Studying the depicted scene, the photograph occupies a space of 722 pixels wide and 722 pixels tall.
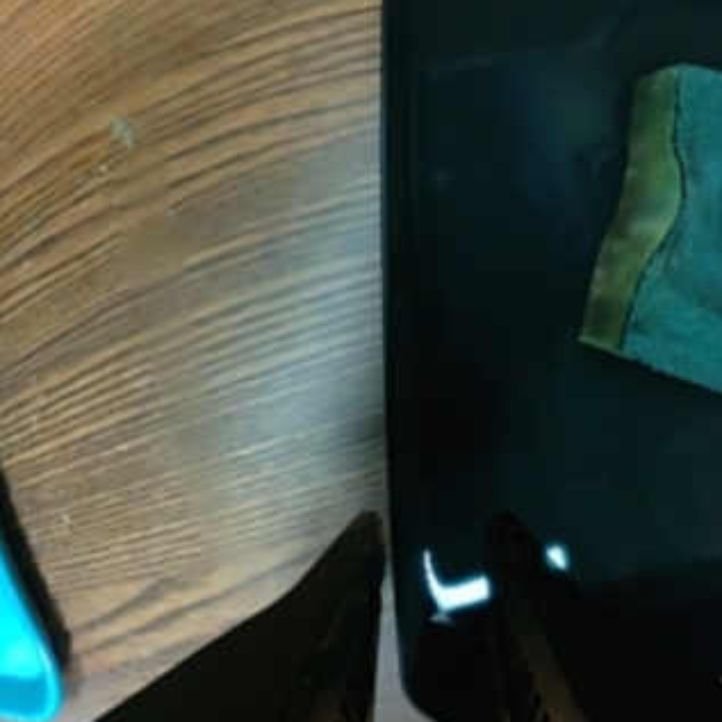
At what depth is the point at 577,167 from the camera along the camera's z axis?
0.394 feet

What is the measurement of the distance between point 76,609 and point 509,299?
0.642ft

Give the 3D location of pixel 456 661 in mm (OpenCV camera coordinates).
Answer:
(26, 90, 121)

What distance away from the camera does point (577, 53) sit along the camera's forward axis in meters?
0.12

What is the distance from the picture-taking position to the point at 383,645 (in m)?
0.14

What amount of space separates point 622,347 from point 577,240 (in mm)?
35

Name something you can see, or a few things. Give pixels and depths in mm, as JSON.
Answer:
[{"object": "green sponge", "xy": [700, 292], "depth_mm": 100}]

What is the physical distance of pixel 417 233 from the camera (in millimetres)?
125

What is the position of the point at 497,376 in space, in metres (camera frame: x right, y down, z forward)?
(0.037, 0.004, 0.126)

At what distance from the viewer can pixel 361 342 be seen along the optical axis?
0.446ft

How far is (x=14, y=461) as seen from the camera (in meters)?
0.15

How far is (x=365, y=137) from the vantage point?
132mm

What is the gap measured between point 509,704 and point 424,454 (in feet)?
0.24

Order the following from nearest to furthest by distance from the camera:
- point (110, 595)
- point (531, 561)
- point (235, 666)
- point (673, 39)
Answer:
point (235, 666), point (531, 561), point (673, 39), point (110, 595)

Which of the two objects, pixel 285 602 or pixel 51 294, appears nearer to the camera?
pixel 285 602

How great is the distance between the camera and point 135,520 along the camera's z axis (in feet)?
0.48

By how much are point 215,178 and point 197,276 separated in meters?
0.03

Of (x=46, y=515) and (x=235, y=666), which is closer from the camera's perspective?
(x=235, y=666)
